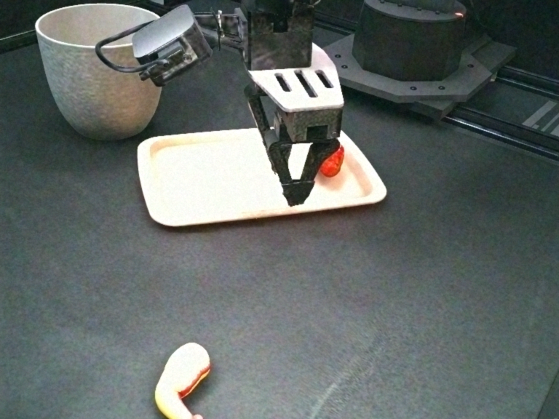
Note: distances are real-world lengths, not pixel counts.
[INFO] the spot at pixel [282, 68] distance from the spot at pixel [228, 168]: 182 mm
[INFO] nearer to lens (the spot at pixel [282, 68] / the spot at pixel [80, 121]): the spot at pixel [282, 68]
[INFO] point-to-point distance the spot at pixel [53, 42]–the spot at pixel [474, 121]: 466 mm
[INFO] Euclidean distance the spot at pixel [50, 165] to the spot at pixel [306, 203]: 250 mm
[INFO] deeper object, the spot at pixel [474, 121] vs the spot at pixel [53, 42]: the spot at pixel [474, 121]
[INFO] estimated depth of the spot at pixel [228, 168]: 609 mm
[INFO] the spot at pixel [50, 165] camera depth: 594 mm
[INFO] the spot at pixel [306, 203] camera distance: 571 mm
